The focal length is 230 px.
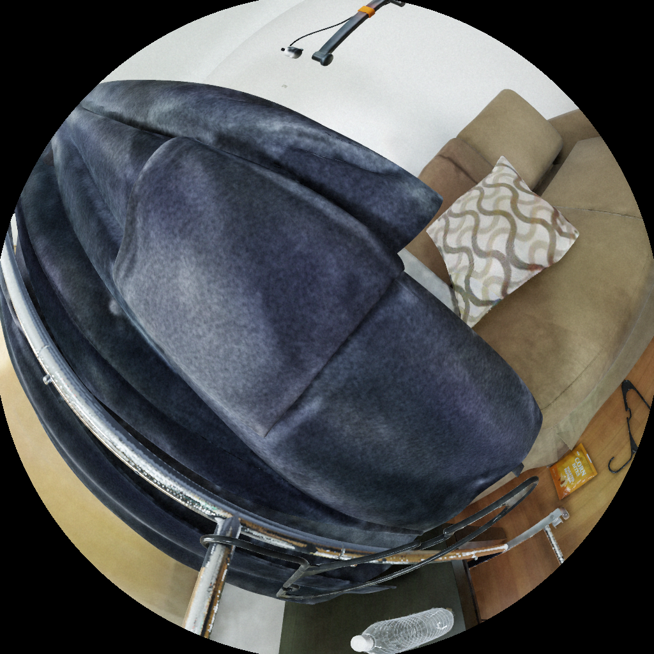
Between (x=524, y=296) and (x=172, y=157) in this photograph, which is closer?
(x=172, y=157)

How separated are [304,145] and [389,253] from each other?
0.084 meters

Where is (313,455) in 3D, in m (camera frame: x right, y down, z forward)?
(-0.009, 0.088, 0.141)

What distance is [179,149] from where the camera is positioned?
0.283 feet

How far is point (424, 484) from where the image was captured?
0.162 meters

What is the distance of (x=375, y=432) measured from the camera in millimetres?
141

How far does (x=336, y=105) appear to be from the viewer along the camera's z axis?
90.8cm

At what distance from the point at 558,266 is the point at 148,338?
0.806 metres

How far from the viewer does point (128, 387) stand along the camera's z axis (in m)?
0.148

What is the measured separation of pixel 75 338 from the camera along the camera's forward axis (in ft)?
0.441

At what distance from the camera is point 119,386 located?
14.6 cm

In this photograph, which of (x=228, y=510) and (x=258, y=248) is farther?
(x=228, y=510)

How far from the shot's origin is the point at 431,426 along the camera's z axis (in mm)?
135

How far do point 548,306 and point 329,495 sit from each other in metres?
0.606

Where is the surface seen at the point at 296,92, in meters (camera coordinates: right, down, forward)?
(-0.190, -1.440, 0.875)

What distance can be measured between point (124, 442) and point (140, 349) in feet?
0.265

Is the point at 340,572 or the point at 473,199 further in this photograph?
the point at 473,199
